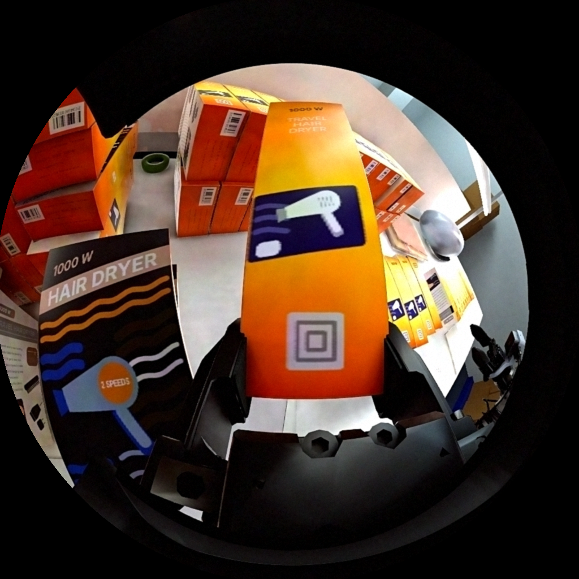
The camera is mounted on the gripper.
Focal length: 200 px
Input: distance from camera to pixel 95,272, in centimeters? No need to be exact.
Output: Approximately 9 cm.
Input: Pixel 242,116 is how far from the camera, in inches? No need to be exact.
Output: It's roughly 7 in from the lens.
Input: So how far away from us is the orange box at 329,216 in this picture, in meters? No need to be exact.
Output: It's 0.08 m away.
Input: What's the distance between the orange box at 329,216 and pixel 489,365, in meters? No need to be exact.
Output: Roughly 0.44 m in a straight line.
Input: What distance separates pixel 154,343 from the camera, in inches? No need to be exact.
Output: Close to 4 in.
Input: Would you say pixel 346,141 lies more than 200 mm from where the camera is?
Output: no
